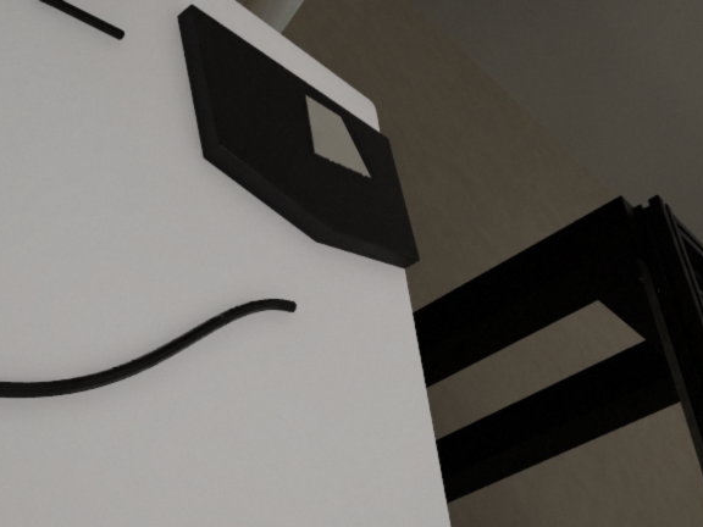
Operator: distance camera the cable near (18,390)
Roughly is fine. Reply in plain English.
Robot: The depth is 0.3 metres.
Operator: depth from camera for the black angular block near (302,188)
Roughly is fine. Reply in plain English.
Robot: 0.4 metres, roughly.
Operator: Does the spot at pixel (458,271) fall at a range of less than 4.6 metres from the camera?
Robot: Yes
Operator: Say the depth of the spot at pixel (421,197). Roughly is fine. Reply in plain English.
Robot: Depth: 2.3 metres.
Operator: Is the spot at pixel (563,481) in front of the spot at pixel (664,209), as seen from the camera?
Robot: No
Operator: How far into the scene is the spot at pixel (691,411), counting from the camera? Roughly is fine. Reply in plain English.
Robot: Its depth is about 0.6 metres.
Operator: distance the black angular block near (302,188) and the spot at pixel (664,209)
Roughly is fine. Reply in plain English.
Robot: I get 0.4 metres.
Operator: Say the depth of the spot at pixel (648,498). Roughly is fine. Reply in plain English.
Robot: Looks like 2.5 metres.
